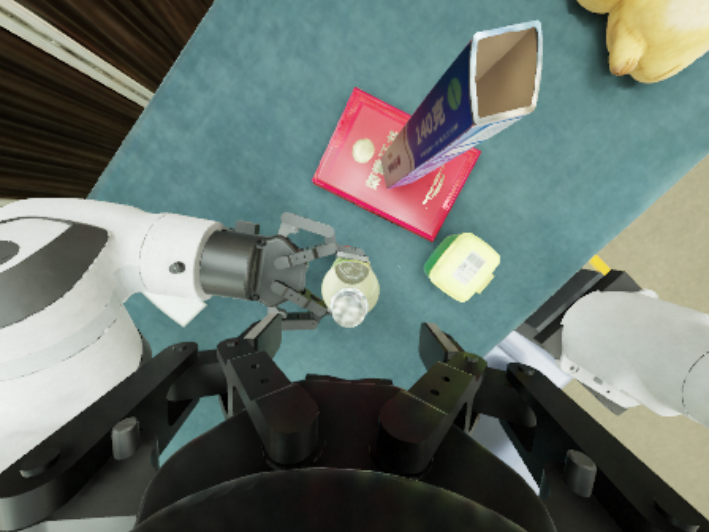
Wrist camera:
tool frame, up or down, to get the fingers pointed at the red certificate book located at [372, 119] Up.
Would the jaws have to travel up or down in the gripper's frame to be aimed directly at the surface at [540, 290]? Down.
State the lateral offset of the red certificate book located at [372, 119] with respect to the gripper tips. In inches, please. 1.2 inches to the right.
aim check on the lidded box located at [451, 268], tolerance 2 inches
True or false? False.
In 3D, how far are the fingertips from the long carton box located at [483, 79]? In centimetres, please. About 22.3 centimetres.
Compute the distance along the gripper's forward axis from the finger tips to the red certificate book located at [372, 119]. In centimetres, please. About 24.1 centimetres.
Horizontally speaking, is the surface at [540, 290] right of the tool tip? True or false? True.
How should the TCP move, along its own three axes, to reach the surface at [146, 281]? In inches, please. 7.6 inches to the left, 0.6 inches up and 2.6 inches forward.
